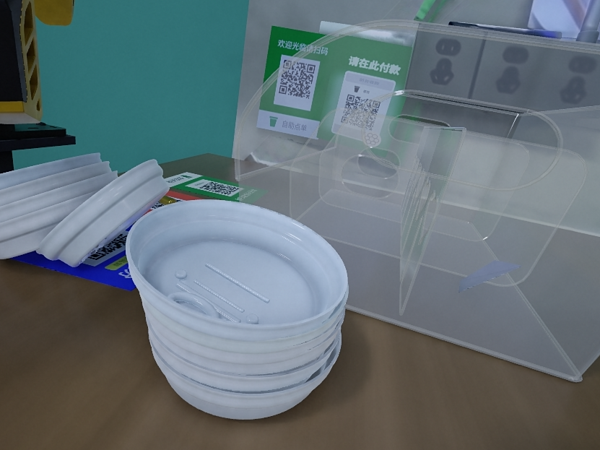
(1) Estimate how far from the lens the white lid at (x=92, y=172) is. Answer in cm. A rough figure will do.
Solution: The camera is 19 centimeters from the white lid at (x=92, y=172).
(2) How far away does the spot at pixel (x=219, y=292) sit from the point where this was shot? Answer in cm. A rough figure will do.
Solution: Maybe 13 centimeters.
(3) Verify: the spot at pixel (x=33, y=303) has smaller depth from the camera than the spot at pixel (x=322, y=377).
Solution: no
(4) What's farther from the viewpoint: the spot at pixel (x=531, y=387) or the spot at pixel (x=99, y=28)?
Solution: The spot at pixel (x=99, y=28), I'd say.
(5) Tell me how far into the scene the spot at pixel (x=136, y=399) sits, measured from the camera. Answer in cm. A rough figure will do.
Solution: The camera is 12 centimeters from the spot at pixel (x=136, y=399).
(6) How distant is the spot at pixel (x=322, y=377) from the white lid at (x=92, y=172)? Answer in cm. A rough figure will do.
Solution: Approximately 17 centimeters.
